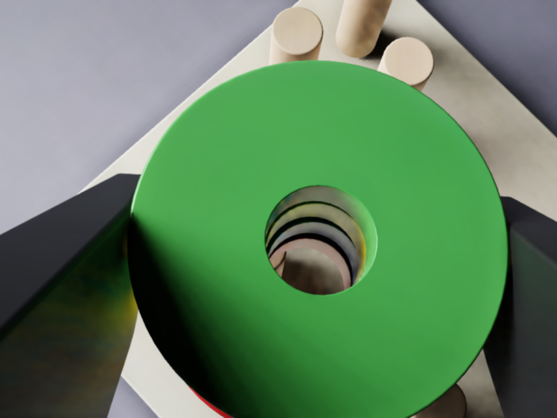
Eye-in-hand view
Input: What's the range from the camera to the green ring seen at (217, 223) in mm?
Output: 93 mm.
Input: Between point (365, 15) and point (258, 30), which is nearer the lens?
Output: Point (365, 15).
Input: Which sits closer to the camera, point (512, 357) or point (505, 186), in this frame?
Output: Point (512, 357).
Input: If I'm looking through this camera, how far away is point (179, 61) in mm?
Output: 198 mm.
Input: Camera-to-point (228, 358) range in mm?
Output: 89 mm.
